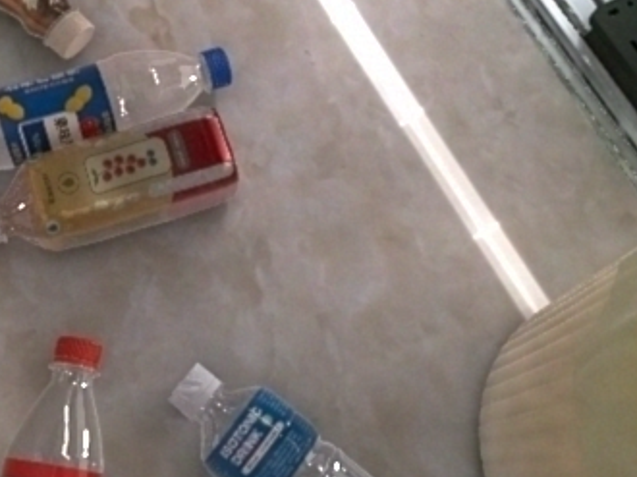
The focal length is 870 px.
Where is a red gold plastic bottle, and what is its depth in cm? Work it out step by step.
Location: (184, 172)
Edges: (97, 137), (126, 233)
Apparent size = sqrt((126 - 97)^2 + (233 - 137)^2) = 100 px
True size ≈ 7.1 cm
Distance from the camera = focal length * true size / apparent size = 870 * 7.1 / 100 = 61.8 cm
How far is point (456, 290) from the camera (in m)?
0.63
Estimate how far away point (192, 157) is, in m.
0.58
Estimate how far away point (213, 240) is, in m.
0.63
